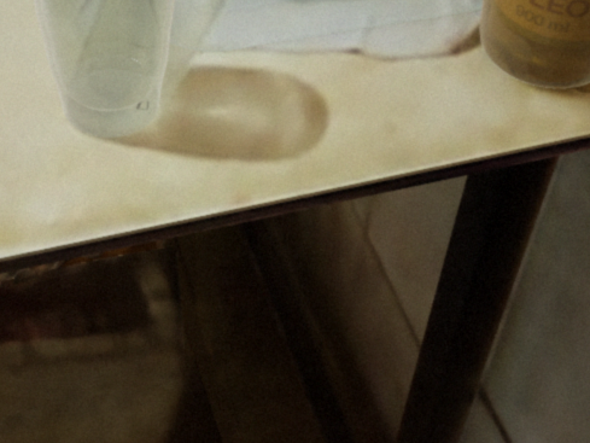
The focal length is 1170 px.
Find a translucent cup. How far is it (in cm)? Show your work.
Location: (118, 13)
Endpoints: (34, 3), (174, 1)
Span in pixels = √((174 − 34)² + (3 − 1)²) = 140 px
Actual span ≈ 6.6 cm
Distance = focal length × actual span / span in pixels = 1170 × 6.6 / 140 = 55.2 cm
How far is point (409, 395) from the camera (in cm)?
107.7
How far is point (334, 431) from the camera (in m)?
1.36
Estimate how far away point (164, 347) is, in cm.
131.3
